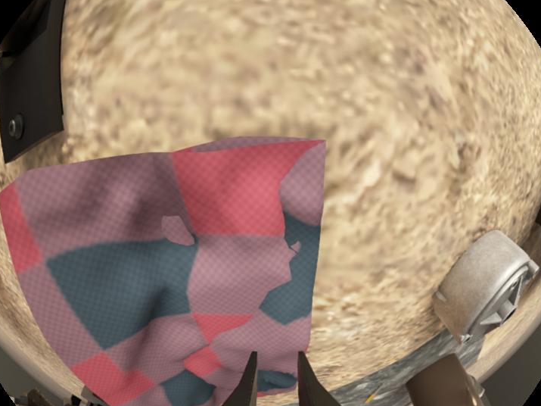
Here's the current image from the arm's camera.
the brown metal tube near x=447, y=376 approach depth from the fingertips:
7.1 cm
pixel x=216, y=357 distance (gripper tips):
5.1 cm
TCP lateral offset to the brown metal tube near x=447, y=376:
Right by 27.3 cm
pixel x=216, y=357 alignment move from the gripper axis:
Left by 4.4 cm, then down by 1.5 cm
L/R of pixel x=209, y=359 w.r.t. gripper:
Left
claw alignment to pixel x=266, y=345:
Left by 0.7 cm, then up by 0.9 cm
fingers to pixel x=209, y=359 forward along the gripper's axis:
2.5 cm
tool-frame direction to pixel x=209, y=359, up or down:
Down
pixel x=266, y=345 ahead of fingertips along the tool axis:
1.1 cm
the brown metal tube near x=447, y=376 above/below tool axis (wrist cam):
Down by 16.8 cm
